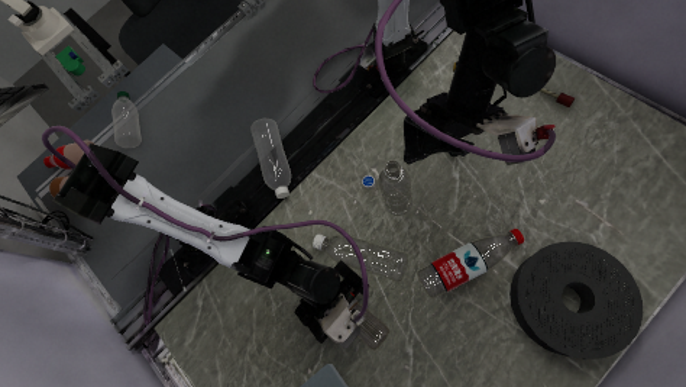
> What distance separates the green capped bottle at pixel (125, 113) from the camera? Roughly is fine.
104 cm
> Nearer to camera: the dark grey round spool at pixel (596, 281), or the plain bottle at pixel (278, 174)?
The dark grey round spool
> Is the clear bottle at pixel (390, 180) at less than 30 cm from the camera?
No
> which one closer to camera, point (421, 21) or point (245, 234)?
Point (245, 234)
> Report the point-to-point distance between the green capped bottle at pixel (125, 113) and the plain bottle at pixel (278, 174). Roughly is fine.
51 cm
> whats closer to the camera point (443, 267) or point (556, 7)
Point (443, 267)
